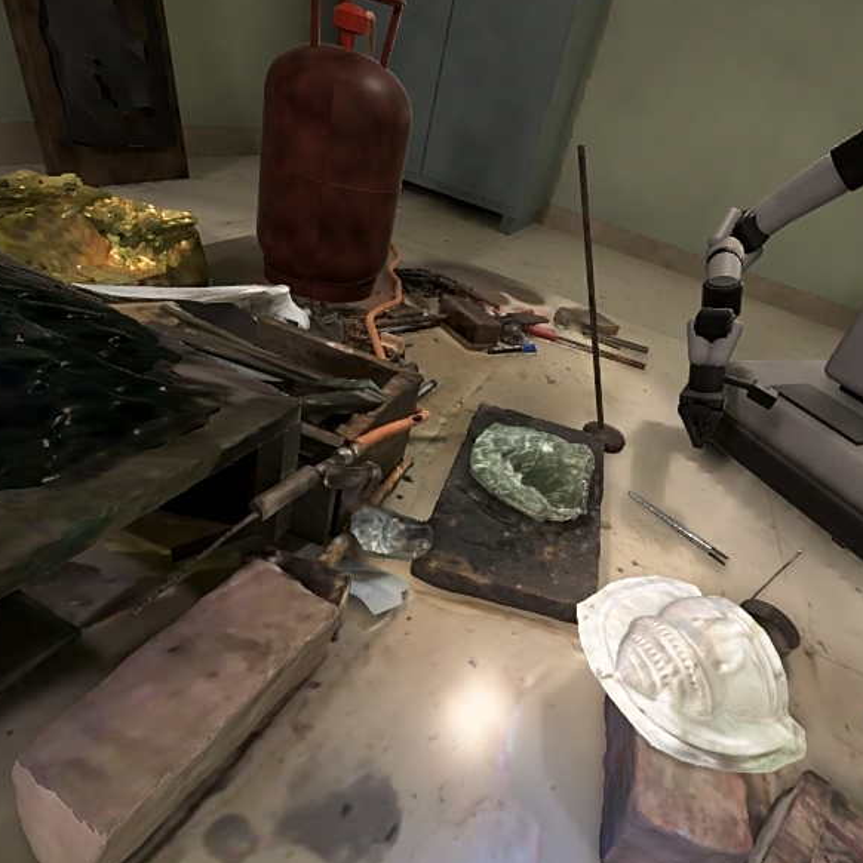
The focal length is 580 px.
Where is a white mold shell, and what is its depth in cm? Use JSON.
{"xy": [688, 668], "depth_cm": 57.6}
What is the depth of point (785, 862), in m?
0.48
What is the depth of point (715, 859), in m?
0.48
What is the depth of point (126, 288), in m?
0.89
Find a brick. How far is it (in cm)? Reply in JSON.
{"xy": [694, 814], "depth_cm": 48.2}
